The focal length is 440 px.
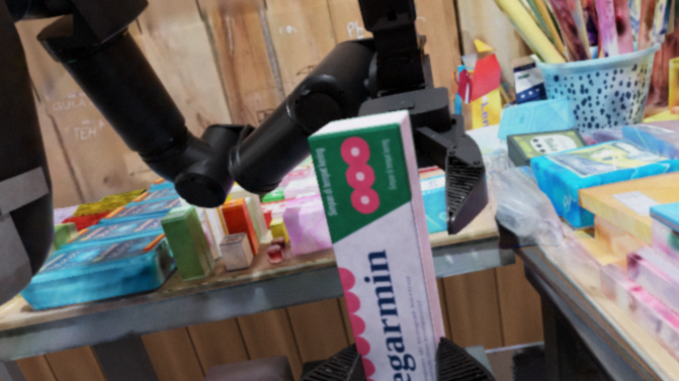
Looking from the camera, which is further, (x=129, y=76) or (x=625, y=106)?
(x=625, y=106)

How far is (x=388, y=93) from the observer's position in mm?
416

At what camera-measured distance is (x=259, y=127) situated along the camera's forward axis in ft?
1.899

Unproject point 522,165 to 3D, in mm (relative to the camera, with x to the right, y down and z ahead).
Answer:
(346, -49, 806)

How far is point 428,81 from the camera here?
18.63 inches

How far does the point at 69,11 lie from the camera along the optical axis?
0.473 m

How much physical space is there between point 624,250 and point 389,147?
1.653 feet

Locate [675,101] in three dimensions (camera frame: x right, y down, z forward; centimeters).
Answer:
(80.6, -21.5, 100.7)

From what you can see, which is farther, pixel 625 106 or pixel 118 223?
pixel 118 223

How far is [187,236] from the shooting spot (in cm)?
76.9

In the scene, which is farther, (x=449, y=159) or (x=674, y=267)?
(x=674, y=267)

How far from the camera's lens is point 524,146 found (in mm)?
826

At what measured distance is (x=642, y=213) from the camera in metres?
0.511

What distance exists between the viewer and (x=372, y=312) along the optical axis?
0.737 feet

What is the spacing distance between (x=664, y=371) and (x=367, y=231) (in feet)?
1.203

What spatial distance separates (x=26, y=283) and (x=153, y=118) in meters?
0.256

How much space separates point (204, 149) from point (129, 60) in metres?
0.154
